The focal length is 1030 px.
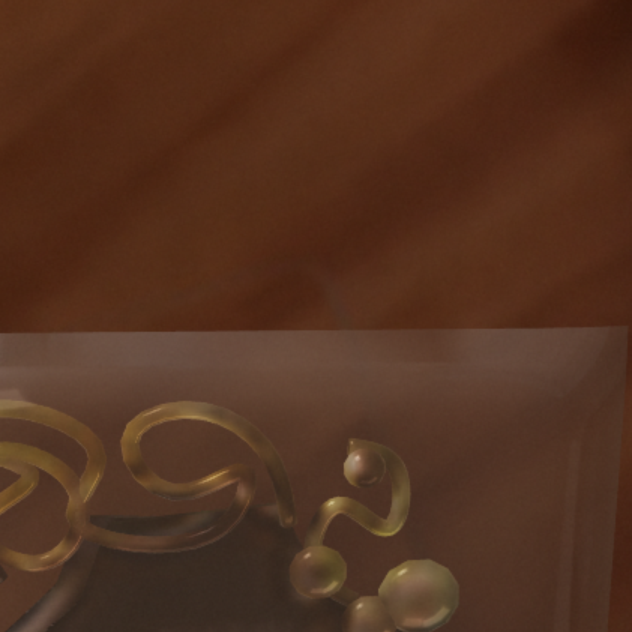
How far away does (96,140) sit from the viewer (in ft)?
0.438

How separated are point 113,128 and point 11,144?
13mm

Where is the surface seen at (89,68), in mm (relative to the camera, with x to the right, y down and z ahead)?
(-29, -32, 132)

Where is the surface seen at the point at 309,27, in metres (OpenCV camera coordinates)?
(-0.001, -0.037, 0.133)

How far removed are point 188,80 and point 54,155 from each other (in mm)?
20

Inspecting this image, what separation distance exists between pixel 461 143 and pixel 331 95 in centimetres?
1.8

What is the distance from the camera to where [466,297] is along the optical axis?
0.463ft

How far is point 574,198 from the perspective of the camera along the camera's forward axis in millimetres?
140

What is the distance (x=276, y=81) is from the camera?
13.4 cm

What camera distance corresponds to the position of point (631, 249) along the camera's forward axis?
0.142 meters

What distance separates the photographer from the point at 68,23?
0.130m

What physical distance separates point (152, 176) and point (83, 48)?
0.060ft

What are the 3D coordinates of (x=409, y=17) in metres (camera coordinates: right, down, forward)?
(0.012, -0.038, 0.133)

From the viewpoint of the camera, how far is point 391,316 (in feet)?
0.462

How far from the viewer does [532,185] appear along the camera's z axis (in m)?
0.139

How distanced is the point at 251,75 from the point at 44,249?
0.117 ft

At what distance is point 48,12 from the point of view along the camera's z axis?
13.0 centimetres
